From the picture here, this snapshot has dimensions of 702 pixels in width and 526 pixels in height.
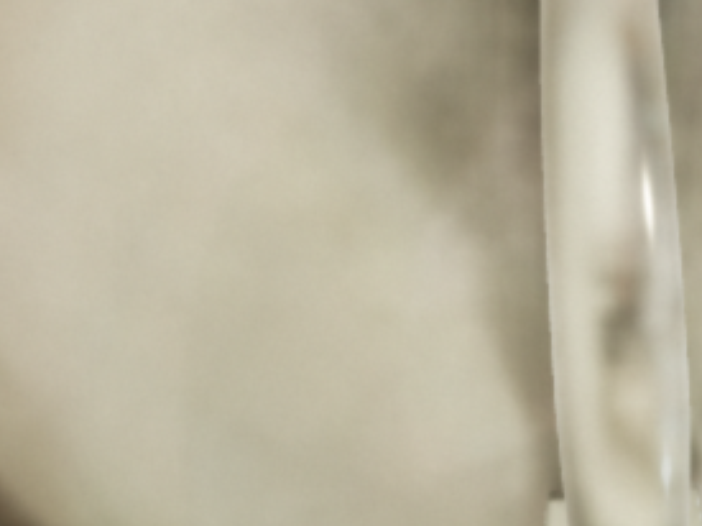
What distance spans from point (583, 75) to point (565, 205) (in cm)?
1.1

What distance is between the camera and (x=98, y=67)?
210mm

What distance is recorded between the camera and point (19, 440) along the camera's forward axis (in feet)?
0.79

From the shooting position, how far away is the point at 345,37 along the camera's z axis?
0.20 meters

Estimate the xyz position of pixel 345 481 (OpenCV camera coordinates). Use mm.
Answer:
(-1, 24, 231)

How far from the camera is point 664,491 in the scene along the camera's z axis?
0.17 m

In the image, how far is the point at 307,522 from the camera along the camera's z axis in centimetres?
23.6

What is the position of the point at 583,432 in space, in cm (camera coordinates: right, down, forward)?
(1.9, 1.4, 17.3)

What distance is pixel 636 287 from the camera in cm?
16.7

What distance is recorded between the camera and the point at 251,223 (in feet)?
0.70

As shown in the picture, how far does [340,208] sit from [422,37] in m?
0.02

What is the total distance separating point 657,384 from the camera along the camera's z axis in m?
0.17

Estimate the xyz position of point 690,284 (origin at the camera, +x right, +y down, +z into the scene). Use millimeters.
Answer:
(35, 2, 211)

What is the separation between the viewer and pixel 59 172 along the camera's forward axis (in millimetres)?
217
